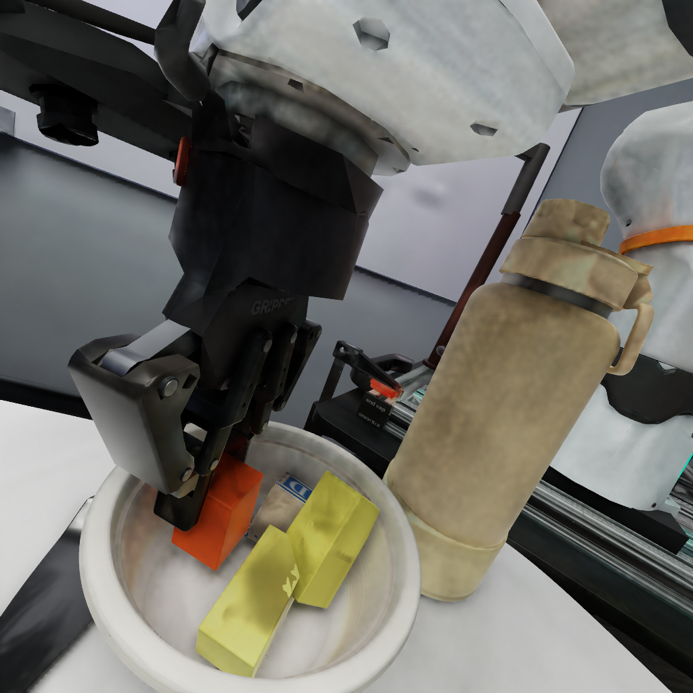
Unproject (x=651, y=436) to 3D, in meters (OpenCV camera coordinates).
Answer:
(0.288, 0.085, 0.318)

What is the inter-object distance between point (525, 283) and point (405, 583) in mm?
170

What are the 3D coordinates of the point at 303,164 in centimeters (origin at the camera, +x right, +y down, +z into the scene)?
(-1.3, -5.5, 10.2)

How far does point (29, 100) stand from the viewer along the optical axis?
0.123 meters

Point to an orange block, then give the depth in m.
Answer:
(212, 530), 0.161 m

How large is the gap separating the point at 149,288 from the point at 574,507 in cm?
137.1

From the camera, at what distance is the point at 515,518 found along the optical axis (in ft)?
0.713

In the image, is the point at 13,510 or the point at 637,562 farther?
the point at 637,562

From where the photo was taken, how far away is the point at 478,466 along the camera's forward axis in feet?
0.654

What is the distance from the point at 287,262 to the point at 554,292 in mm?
153

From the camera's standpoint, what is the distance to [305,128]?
0.104 m

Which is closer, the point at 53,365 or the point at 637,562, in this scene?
the point at 637,562

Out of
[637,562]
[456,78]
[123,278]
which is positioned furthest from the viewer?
[123,278]

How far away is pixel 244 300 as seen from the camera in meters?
0.123

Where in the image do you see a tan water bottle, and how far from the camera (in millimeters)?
(509,403), 189 millimeters

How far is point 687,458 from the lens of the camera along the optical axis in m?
0.334

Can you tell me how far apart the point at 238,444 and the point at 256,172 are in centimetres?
13.8

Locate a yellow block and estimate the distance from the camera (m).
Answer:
(316, 526), 0.184 m

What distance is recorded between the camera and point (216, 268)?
0.359ft

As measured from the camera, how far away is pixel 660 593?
302mm
